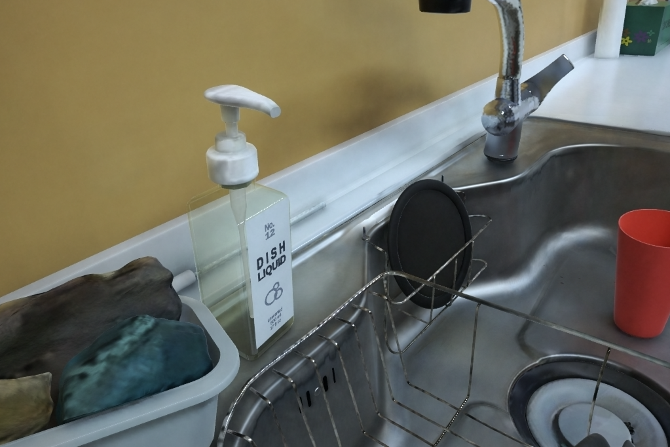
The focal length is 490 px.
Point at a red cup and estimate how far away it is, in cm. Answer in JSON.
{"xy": [642, 280], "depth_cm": 58.8}
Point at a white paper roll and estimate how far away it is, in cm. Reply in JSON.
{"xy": [610, 10], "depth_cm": 123.3}
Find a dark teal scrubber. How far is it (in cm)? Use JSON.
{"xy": [138, 367], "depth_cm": 27.0}
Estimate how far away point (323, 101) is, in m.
0.58
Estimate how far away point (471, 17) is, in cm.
80.8
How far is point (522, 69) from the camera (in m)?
1.00
